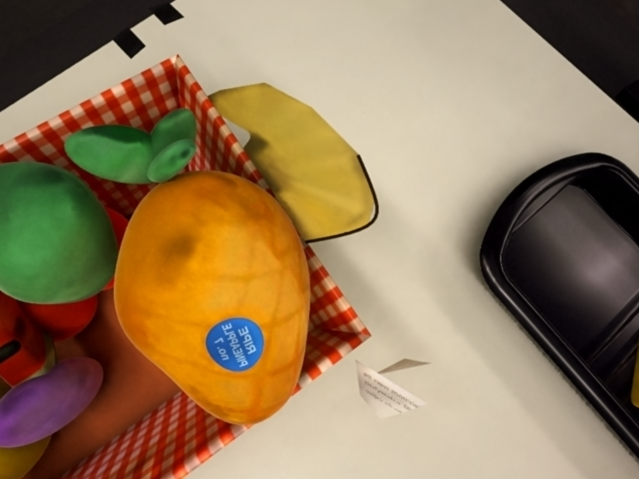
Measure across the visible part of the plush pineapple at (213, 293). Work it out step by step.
Real span ≈ 13.1 cm
Opposite edges: (159, 120), (254, 423)
Span in pixels = √((254 − 159)² + (423 − 120)²) = 318 px
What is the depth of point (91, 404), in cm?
23.8
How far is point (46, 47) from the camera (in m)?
1.150
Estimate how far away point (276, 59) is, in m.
0.310
